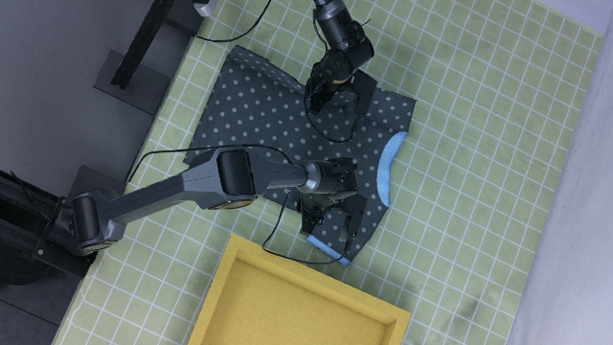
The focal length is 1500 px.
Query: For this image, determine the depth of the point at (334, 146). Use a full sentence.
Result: The distance from the camera to the point at (334, 146) comes out to 293 cm.
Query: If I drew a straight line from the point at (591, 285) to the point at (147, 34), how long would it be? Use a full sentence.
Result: The straight-line distance between the point at (591, 285) and the point at (147, 34) is 90 cm.
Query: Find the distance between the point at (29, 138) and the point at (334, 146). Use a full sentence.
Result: The point at (29, 138) and the point at (334, 146) sit about 59 cm from each other.
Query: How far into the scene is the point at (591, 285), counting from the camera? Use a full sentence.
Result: The estimated depth of the point at (591, 285) from the camera is 265 cm.
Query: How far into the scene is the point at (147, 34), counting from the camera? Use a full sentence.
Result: The distance from the camera to the point at (147, 34) comes out to 260 cm.
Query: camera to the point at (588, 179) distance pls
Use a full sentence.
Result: The image puts the point at (588, 179) at a depth of 290 cm.
